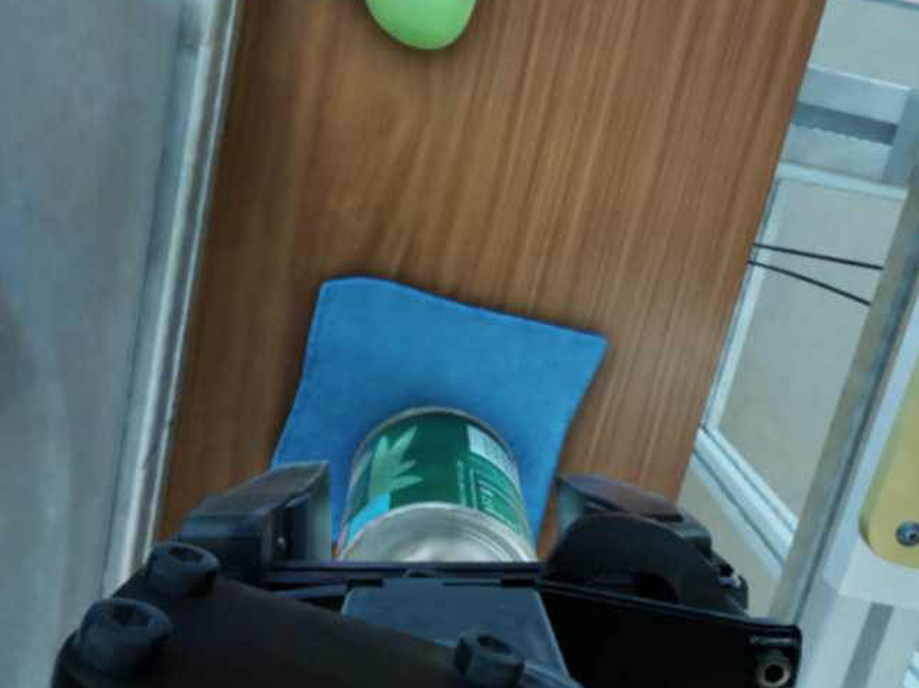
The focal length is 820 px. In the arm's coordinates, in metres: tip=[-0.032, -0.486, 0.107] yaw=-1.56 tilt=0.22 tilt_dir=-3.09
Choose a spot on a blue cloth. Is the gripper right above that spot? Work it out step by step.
Blue cloth: at (470, 349)
Going straight down, the gripper lands at: (438, 351)
Gap right in the image ~ 0.013 m
Gap up in the image ~ 0.001 m
Image right, in the arm's axes = (cos(yaw), sin(yaw)) = (cos(-1.56), sin(-1.56)) = (0.011, -1.000)
Image up, in the arm's axes = (-sin(yaw), cos(yaw)) = (1.000, 0.011)
Move = gap right * image right + gap up * image up = 0.013 * (0.011, -1.000) + 0.001 * (1.000, 0.011) = (0.001, -0.013) m
Target = tip + move = (-0.032, -0.486) + (0.001, -0.013) = (-0.031, -0.499) m
Distance to move = sqrt(0.001**2 + (-0.013)**2) = 0.013 m
Lined up (within 0.02 m)? 0.013 < 0.02, so yes
